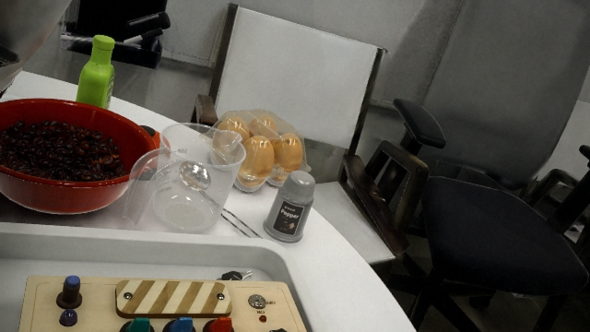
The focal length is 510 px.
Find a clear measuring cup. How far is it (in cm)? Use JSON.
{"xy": [179, 176], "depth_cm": 45.7}
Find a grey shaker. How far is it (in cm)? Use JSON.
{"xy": [292, 209], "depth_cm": 52.0}
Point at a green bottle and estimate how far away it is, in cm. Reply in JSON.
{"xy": [91, 93], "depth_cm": 55.6}
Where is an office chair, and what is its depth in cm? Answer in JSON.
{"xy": [509, 137], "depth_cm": 153.2}
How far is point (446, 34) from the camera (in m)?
1.57
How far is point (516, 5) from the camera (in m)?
1.43
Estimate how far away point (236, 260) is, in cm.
46.3
